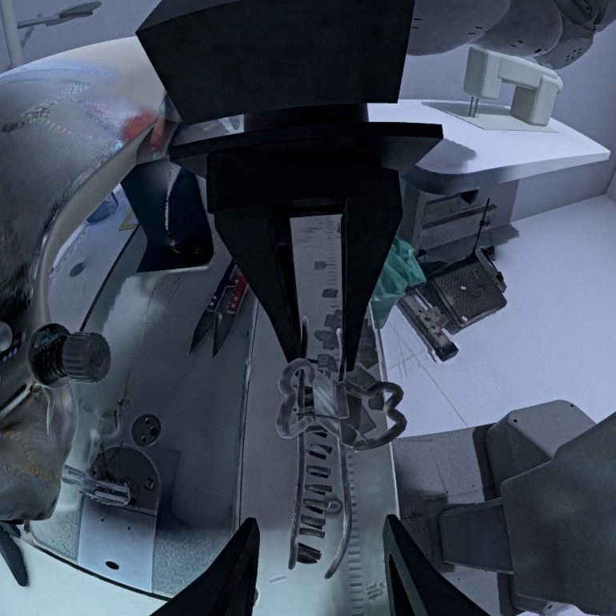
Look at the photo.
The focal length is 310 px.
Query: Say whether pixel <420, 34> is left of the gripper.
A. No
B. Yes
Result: A
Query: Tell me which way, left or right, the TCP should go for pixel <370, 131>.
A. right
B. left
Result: A
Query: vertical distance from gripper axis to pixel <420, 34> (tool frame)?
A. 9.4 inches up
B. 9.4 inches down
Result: A
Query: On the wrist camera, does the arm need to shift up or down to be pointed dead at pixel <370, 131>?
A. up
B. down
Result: A
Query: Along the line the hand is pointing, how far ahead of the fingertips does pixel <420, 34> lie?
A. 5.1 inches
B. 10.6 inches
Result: A
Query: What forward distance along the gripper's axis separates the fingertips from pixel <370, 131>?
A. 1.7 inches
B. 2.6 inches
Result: A
